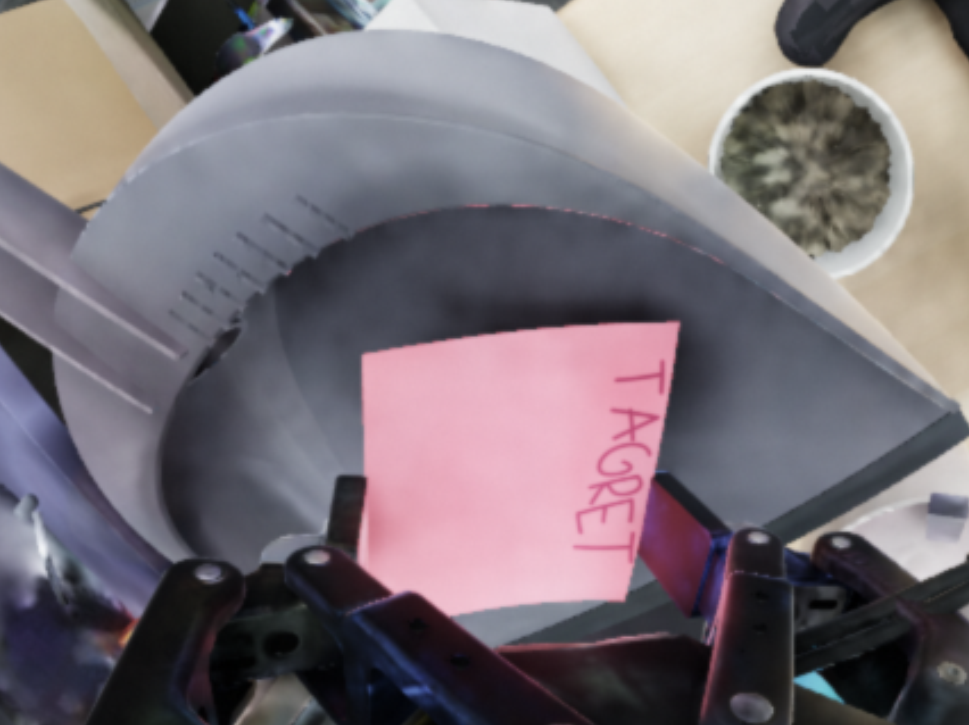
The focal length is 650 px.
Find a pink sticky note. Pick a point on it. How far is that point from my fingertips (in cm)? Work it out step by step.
Where the fingertips would meet: at (501, 495), depth: about 16.6 cm
Pink sticky note: at (537, 480), depth: about 15.9 cm
Ahead = object depth - fingertip depth = 15.9 - 16.6 = -0.7 cm
Right of the fingertips: about 0.8 cm
Down from the fingertips: about -0.5 cm
Distance = sqrt(ahead^2 + right^2 + down^2) = sqrt((-0.7)^2 + 0.8^2 + (-0.5)^2) = 1.2 cm
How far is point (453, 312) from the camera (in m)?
0.188
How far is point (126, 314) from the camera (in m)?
0.126
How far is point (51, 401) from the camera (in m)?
0.864
